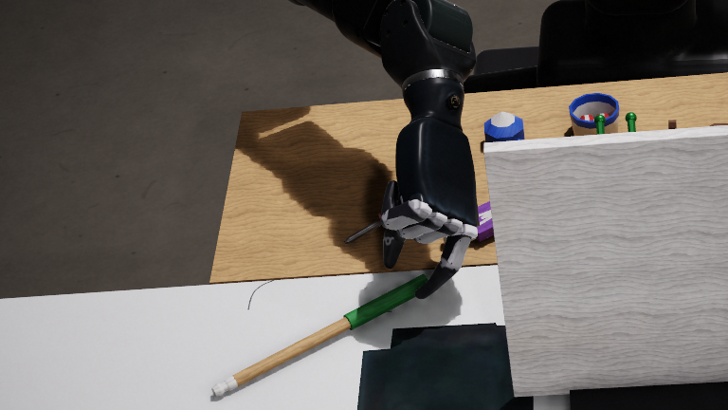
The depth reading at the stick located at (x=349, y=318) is 5 feet.
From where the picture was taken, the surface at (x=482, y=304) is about 5 feet away.
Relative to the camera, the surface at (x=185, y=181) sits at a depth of 10 feet.
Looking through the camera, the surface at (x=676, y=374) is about 5 feet away.
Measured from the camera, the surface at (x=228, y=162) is 10 feet away.
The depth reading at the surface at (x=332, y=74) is 11 feet.
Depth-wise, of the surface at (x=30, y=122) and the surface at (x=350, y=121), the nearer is the surface at (x=350, y=121).
